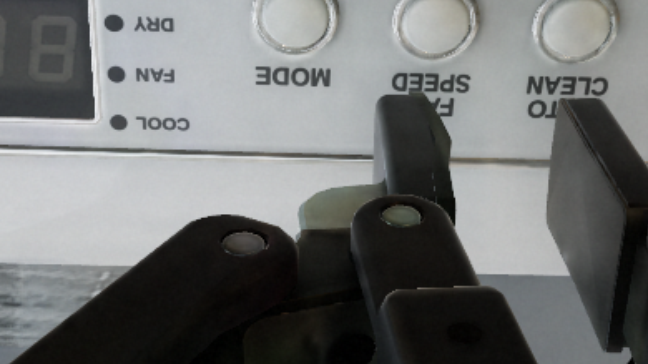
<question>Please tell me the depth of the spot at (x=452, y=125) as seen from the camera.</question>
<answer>About 21.3 cm.</answer>
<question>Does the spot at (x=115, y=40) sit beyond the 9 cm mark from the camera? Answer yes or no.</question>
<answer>Yes.</answer>
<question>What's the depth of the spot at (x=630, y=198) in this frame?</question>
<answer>About 14.0 cm.</answer>
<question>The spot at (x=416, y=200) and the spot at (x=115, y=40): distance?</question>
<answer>About 9.2 cm.</answer>
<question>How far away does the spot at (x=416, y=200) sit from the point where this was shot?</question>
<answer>About 13.1 cm.</answer>
